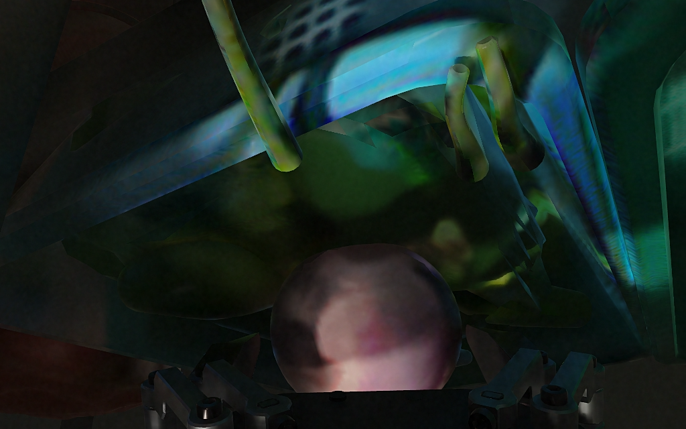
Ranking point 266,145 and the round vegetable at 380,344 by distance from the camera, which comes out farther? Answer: the round vegetable at 380,344
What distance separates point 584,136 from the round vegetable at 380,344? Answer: roughly 92 millimeters
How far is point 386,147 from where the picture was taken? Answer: roughly 164 millimeters
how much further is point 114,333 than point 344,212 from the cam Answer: roughly 99 millimeters
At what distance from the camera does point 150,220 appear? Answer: roughly 194 millimeters
